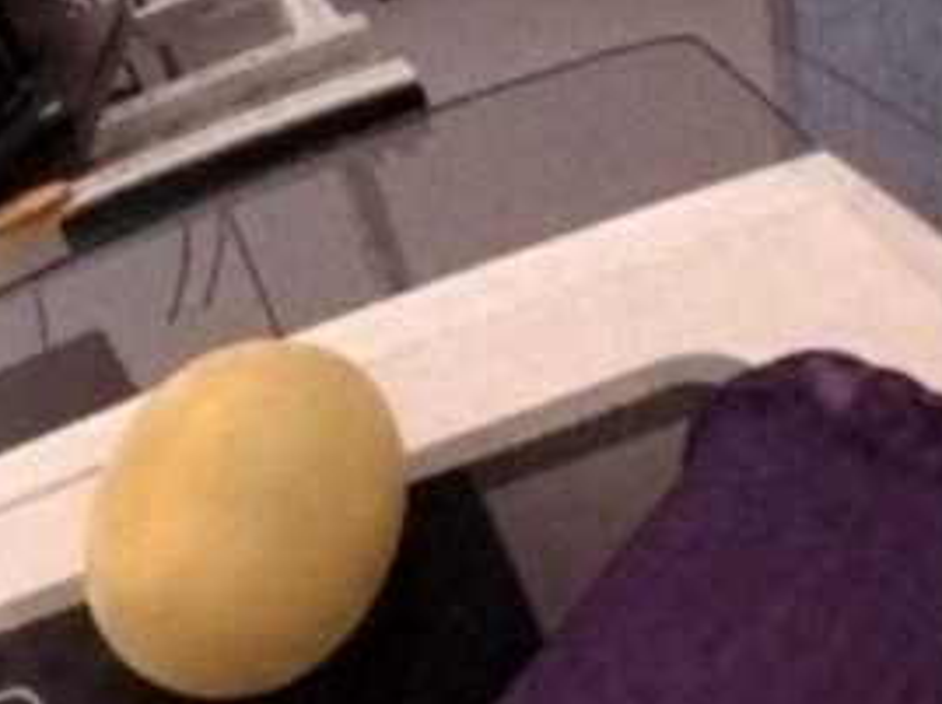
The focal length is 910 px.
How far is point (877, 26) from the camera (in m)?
0.235
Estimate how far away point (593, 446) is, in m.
0.118
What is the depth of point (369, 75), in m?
0.252
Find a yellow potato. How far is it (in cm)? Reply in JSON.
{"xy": [229, 513], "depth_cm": 8.6}
